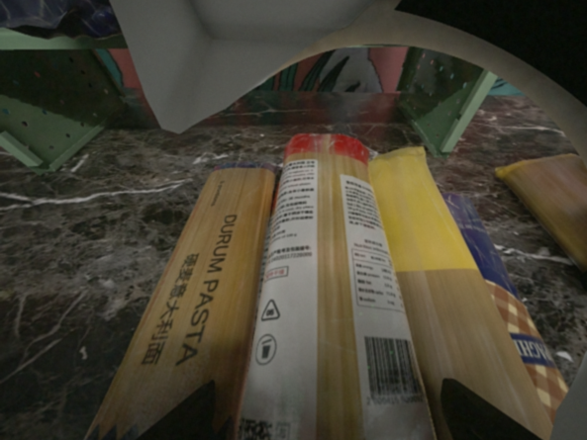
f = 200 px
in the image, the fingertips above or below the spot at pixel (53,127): below
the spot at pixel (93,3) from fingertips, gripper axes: left by 13.2 centimetres, up by 18.8 centimetres, forward by 6.4 centimetres
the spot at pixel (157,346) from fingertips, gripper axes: left by 8.8 centimetres, up by 0.4 centimetres, forward by 2.2 centimetres
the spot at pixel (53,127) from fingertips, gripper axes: left by 33.9 centimetres, up by 16.3 centimetres, forward by 20.3 centimetres
